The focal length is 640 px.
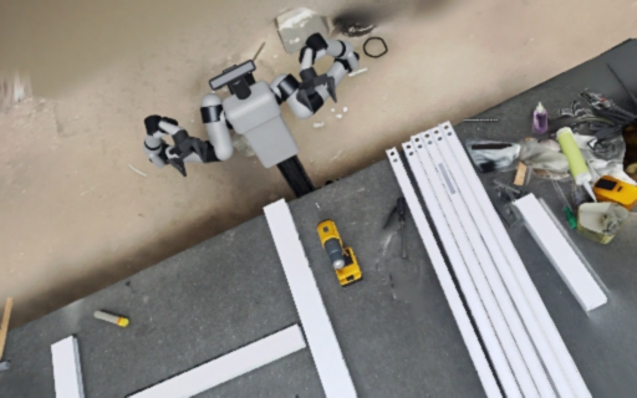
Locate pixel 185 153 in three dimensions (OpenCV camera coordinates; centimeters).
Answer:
(-46.4, -15.9, 225.1)

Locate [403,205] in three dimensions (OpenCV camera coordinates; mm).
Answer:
(299, 24, 2254)

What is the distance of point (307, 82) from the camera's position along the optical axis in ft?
7.202

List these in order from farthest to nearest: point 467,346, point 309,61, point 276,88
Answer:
point 276,88
point 309,61
point 467,346

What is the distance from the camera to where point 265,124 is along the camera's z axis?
99.80 inches

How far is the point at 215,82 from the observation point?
7.592 feet

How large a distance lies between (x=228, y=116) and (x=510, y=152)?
1032 millimetres

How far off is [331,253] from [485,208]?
535mm

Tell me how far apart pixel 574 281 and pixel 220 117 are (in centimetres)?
137.2

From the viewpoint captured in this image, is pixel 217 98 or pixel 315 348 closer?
pixel 315 348

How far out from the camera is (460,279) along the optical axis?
1.999m

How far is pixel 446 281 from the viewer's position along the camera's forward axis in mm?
2009

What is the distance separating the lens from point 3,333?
249.5 cm

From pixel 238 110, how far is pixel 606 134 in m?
1.294

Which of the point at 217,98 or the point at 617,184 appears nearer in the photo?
the point at 617,184

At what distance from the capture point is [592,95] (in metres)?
2.273

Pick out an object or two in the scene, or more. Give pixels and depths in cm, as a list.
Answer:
- short white profile (535, 223): 207.1 cm
- long white bar (331, 368): 201.6 cm

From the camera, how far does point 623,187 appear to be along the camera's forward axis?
2027 millimetres
